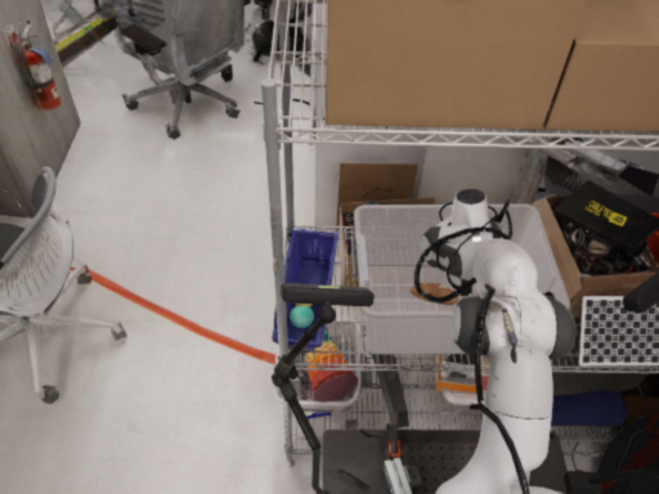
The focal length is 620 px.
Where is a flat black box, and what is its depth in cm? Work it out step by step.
Position in the image: (591, 197)
Edge pixels: (569, 195), (649, 236)
Size in pixels = √((649 - 569)² + (236 - 195)²) = 90 px
Real size ≈ 25.3 cm
Depth = focal length · real size / size in pixels = 620 · 25.3 / 90 = 174.3 cm
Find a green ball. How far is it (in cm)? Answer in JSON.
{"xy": [304, 319], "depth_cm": 176.8}
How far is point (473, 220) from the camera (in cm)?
145.9
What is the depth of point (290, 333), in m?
1.797
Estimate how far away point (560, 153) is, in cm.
222.7
